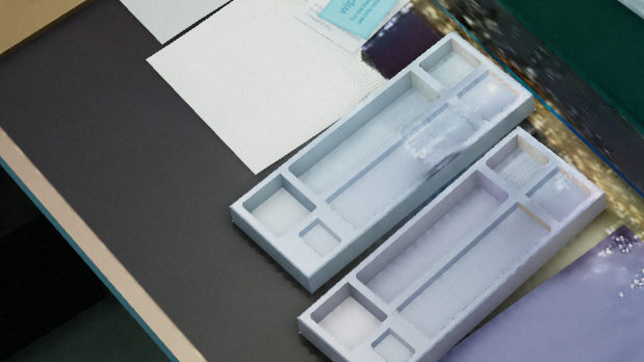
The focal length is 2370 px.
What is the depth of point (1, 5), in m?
2.09
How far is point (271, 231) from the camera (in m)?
1.94
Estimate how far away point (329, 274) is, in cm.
191.0
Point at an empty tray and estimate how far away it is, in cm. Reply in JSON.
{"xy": [511, 221], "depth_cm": 191.5}
